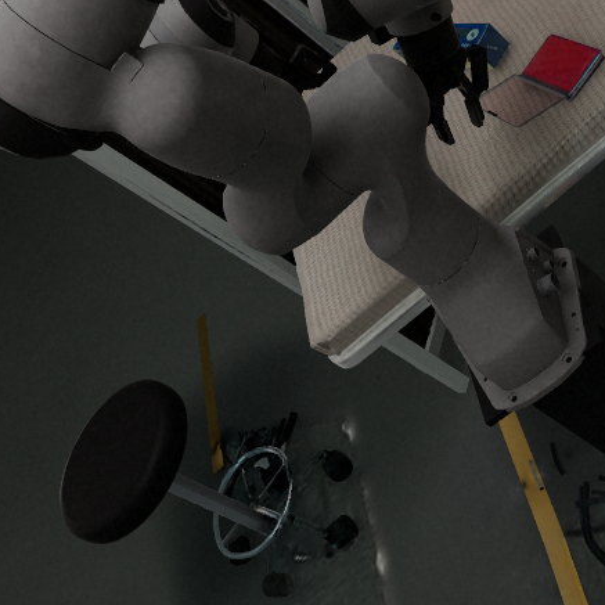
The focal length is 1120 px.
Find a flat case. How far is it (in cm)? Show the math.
Pixel: (532, 98)
Opposite edges: (501, 119), (587, 45)
Size in the image = √((587 − 501)² + (119 − 45)²) = 113 px
Actual size ≈ 15.7 cm
Distance = focal length × actual size / size in the image = 1120 × 15.7 / 113 = 155.6 cm
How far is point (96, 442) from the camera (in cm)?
224.6
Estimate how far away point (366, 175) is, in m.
1.14
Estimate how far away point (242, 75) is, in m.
0.96
